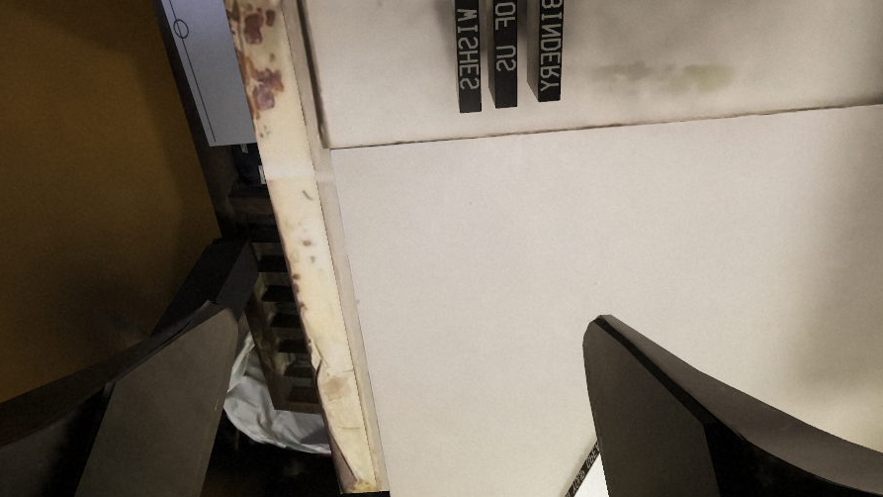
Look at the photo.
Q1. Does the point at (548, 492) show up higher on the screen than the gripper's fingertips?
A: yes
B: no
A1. B

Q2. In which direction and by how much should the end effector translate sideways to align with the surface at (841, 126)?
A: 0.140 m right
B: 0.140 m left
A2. A

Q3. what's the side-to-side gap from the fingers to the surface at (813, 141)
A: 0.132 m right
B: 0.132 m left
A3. A

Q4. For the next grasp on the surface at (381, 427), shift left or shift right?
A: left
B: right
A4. A

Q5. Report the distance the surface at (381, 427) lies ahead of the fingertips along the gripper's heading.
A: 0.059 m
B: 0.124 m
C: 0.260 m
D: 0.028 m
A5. D

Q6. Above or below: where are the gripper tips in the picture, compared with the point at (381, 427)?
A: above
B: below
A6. A

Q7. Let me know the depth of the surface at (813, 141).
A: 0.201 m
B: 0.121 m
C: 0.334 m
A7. A

